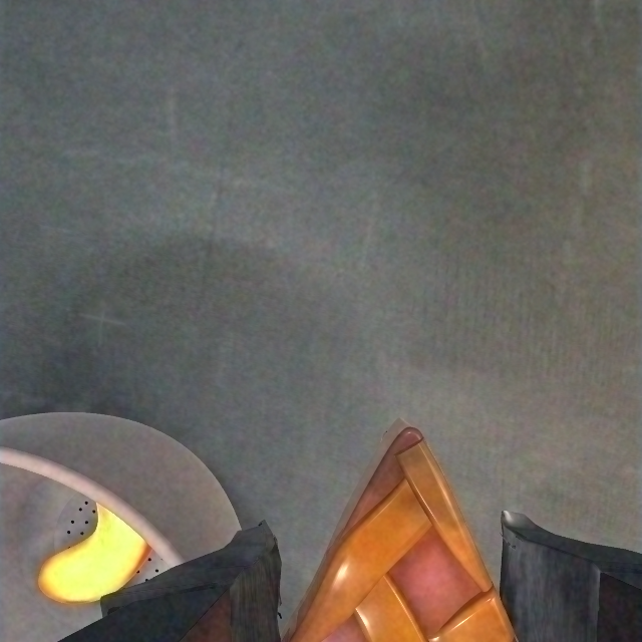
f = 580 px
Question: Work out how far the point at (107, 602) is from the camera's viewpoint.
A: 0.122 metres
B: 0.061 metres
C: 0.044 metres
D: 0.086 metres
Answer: B

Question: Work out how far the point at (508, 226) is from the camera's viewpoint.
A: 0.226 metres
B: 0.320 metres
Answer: A

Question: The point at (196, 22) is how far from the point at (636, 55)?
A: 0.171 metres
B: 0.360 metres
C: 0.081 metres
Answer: A

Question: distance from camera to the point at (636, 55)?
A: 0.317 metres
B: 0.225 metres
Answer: B

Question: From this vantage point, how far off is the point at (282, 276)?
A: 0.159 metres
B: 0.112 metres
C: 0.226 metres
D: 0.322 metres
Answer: C

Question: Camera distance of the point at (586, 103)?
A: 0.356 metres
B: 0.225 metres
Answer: B

